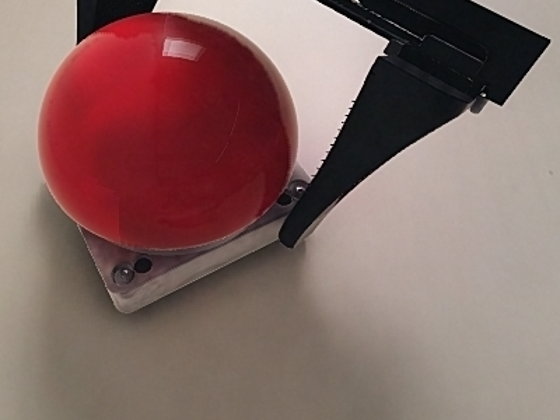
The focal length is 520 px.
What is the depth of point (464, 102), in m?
0.13
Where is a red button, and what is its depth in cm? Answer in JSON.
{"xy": [164, 115], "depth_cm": 14.6}
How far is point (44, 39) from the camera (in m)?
0.27
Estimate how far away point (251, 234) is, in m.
0.19
